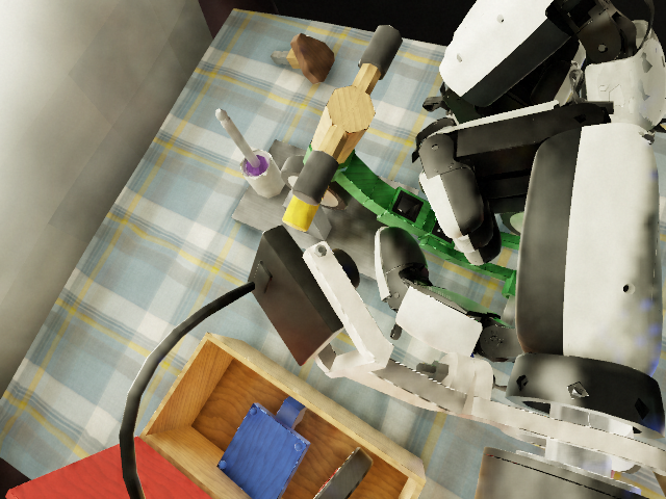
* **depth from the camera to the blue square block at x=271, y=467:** 27.0 centimetres
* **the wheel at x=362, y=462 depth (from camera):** 25.6 centimetres
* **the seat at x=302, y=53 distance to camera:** 37.7 centimetres
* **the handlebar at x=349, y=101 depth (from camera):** 19.1 centimetres
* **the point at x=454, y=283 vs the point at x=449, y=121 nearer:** the point at x=449, y=121
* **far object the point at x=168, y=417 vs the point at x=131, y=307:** the point at x=131, y=307
